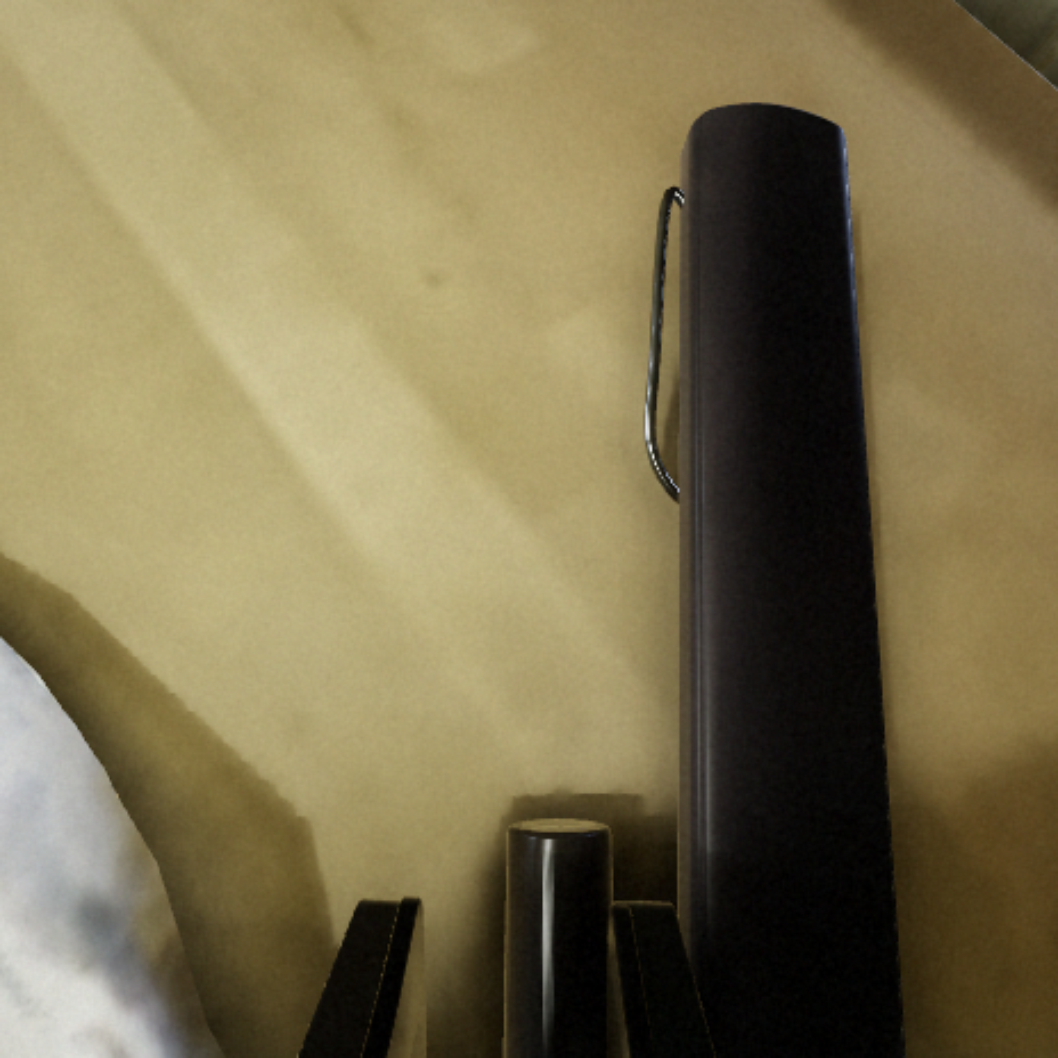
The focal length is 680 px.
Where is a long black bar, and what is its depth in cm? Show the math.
Position in the image: (751, 566)
Edge pixels: (679, 589), (875, 576)
Size in the image = sqrt((875 - 679)**2 + (589 - 576)**2) = 196 px
True size ~ 2.7 cm
Depth = focal length * true size / size in the image = 680 * 2.7 / 196 = 9.4 cm
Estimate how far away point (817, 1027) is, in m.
0.079
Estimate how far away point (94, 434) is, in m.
0.112
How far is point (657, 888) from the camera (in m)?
0.098
